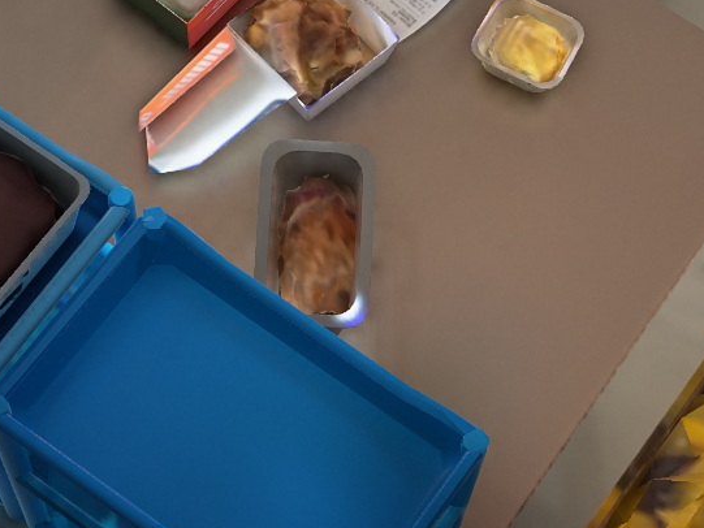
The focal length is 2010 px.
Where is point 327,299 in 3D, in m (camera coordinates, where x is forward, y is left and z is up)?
(1.691, 0.021, -0.030)

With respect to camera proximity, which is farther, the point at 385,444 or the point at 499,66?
the point at 499,66

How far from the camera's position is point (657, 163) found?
180.8 centimetres

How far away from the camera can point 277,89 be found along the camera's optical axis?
176.8 cm

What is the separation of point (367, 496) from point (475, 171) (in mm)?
485

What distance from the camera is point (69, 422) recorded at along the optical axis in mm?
1400

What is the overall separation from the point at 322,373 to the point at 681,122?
0.554 m

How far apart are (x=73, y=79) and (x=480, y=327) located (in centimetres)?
43.0

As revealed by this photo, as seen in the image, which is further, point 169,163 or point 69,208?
point 169,163

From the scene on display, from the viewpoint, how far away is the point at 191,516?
137.9 centimetres

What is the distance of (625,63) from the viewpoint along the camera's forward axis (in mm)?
1845

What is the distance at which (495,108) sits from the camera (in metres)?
1.821

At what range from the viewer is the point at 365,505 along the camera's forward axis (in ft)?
4.551

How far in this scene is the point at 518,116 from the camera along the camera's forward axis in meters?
1.819

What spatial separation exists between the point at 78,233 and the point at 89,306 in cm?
6.8

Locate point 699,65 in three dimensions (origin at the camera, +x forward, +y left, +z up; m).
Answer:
(1.847, -0.320, 0.183)

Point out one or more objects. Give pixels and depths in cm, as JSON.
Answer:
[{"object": "grey food pan", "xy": [342, 158], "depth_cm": 170.8}]

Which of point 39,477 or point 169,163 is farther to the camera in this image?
point 169,163
